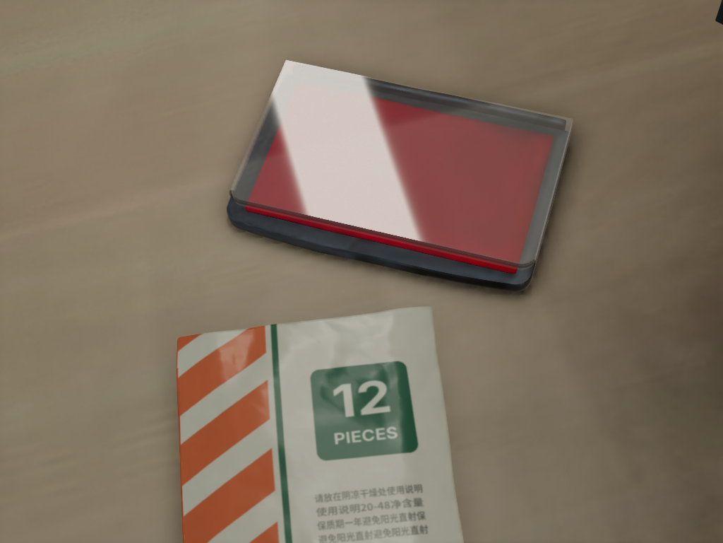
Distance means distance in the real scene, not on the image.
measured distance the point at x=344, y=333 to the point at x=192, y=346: 51 millimetres
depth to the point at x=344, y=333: 403 millimetres
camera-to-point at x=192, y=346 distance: 403 millimetres
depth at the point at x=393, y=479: 375 millimetres
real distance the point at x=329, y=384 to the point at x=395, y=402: 23 millimetres
